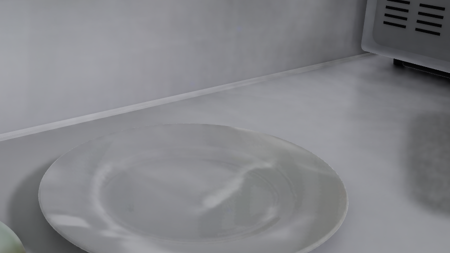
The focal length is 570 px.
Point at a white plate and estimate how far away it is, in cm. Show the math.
Location: (140, 212)
Edge pixels: (38, 199), (347, 199)
Size in the image = 347 − 38 = 309 px
Real size ≈ 22.8 cm
Distance = focal length × real size ÷ size in the image = 570 × 22.8 ÷ 309 = 42.1 cm
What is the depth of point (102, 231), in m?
0.386
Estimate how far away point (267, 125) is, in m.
0.614
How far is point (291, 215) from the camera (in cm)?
41.2
